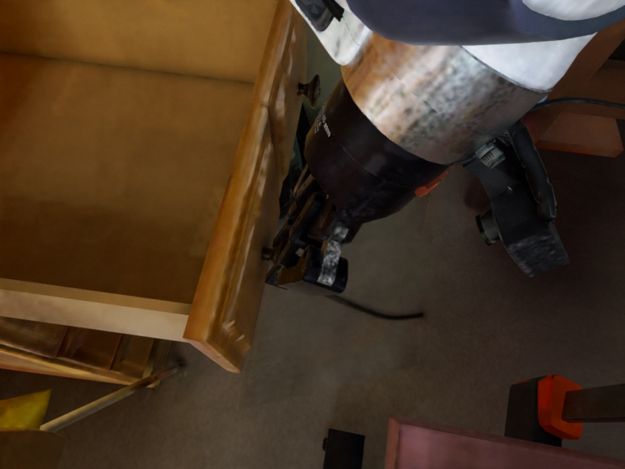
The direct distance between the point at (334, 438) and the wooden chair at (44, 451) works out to 484 mm.
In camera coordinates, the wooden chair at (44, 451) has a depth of 367 mm.
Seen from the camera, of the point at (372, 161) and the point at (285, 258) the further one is the point at (285, 258).
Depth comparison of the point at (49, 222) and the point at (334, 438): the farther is the point at (334, 438).
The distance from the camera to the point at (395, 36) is 89 mm.
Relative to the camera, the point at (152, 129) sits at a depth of 439 mm.
